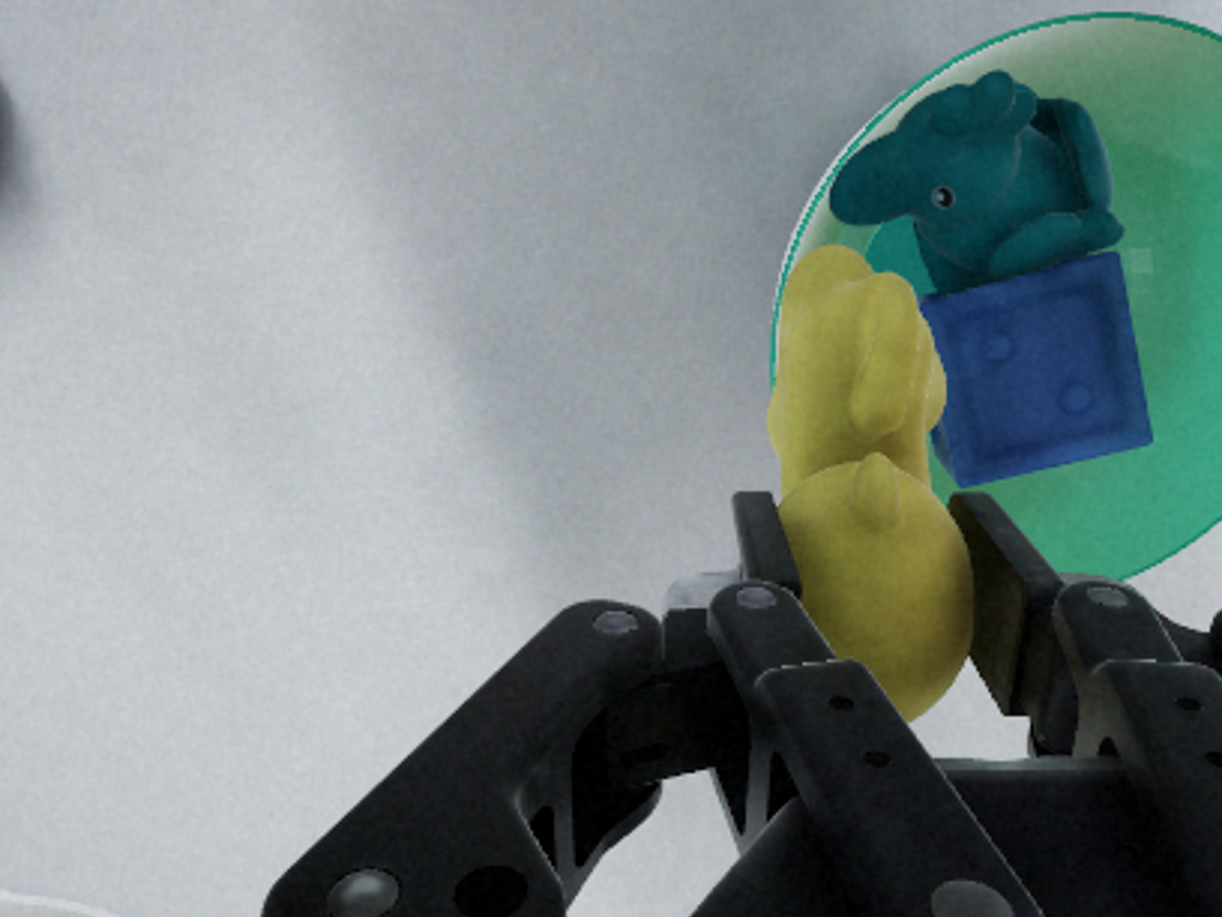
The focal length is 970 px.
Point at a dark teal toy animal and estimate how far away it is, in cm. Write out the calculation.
Pixel: (986, 163)
Opposite edges: (857, 226), (1101, 141)
Size in the image = √((1101 − 857)² + (226 − 141)²) = 258 px
Physical size ≈ 6.5 cm
Depth = focal length × physical size ÷ size in the image = 970 × 6.5 ÷ 258 = 24.4 cm
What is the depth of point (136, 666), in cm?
35.8
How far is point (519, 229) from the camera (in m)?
0.304
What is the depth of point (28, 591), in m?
0.341
